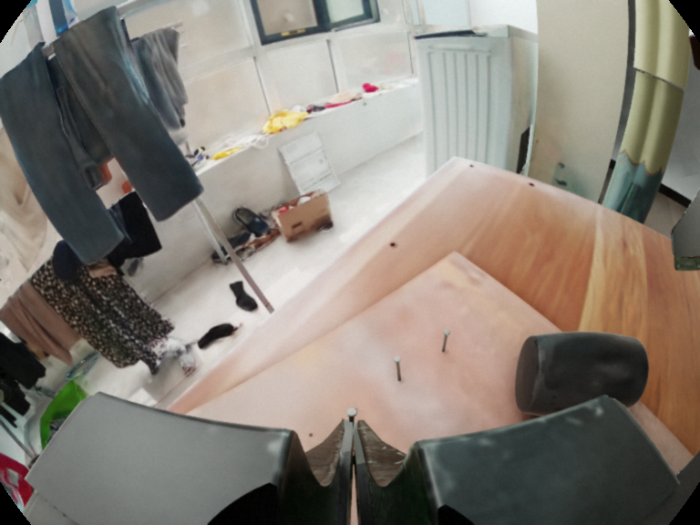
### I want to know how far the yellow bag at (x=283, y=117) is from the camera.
approx. 1613 mm

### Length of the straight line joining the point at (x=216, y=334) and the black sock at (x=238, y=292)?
approx. 250 mm

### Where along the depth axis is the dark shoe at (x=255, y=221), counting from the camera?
approx. 1535 mm

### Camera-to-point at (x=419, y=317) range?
approx. 211 mm

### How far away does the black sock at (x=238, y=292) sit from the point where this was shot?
approx. 1299 mm

